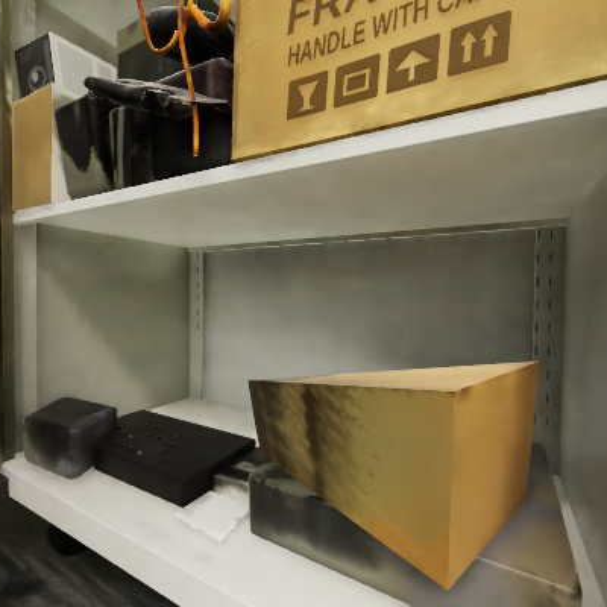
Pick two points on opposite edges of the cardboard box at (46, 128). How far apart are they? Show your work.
Actual size ≈ 19.0 cm
Endpoints: (46, 84), (46, 206)
Apparent size = 206 - 84 = 122 px
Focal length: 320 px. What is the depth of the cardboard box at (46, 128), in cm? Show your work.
Distance = focal length · actual size / apparent size = 320 · 19.0 / 122 = 49.8 cm
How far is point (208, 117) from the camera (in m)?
0.38
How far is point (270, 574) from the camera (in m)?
0.34
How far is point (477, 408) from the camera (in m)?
0.24
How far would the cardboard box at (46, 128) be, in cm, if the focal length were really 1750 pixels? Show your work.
Distance = focal length · actual size / apparent size = 1750 · 19.0 / 122 = 272.5 cm
